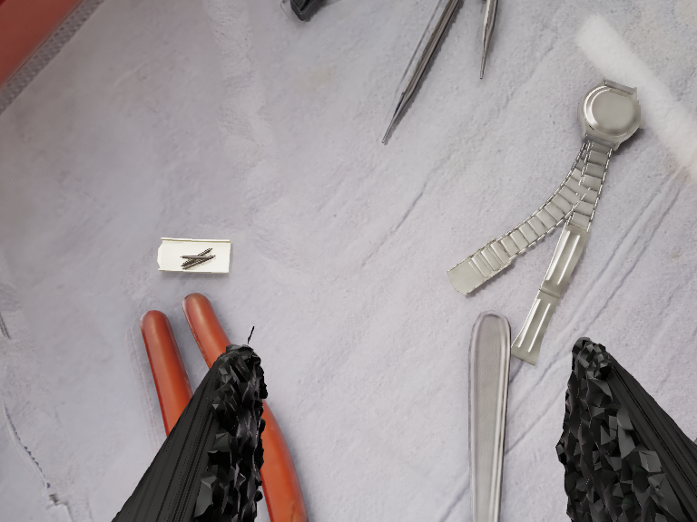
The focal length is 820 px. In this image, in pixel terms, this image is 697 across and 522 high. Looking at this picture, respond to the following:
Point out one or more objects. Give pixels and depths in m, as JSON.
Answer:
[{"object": "orange handled pliers", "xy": [176, 401], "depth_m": 0.320}, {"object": "small silver wristwatch", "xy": [617, 108], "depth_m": 0.351}, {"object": "silver knife", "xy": [481, 430], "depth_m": 0.325}]

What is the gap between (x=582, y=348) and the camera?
108mm

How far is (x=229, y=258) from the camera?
34.2 centimetres

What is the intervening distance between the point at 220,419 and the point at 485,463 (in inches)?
9.75

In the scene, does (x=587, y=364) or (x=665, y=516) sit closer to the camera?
(x=665, y=516)

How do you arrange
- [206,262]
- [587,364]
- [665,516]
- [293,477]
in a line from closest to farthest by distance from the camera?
[665,516], [587,364], [293,477], [206,262]

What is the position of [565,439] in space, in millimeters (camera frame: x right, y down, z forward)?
(30, 25, 114)

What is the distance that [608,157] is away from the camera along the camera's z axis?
351mm

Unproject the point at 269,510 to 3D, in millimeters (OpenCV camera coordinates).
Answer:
(-30, 96, 312)

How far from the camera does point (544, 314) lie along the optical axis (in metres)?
0.337

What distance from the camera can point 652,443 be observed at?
8.9 centimetres

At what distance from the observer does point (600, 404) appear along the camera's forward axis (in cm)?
10.1

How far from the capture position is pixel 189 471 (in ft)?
0.278

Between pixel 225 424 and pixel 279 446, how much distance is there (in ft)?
0.758

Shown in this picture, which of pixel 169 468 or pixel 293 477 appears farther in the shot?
pixel 293 477

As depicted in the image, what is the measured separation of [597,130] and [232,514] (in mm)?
295

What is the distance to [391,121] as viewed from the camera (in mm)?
354

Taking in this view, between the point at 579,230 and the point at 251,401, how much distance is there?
0.867ft
